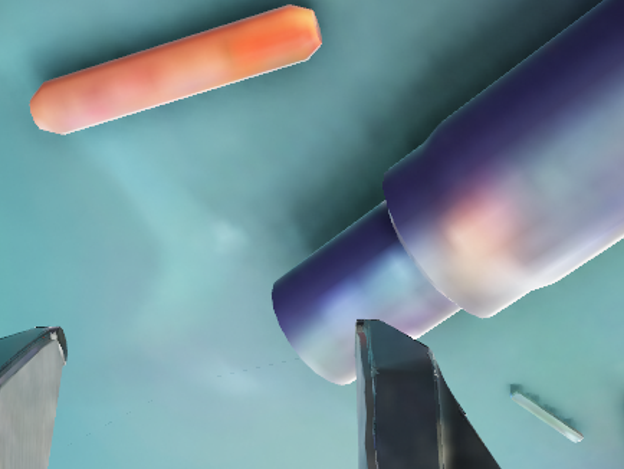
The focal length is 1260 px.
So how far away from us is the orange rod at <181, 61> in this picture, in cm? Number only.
19.6
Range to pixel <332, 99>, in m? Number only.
0.210
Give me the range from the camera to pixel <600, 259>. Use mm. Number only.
230
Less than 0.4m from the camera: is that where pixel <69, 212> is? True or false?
true
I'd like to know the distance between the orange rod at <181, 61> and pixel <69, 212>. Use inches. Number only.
1.6
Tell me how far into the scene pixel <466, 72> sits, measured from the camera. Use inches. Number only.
8.2
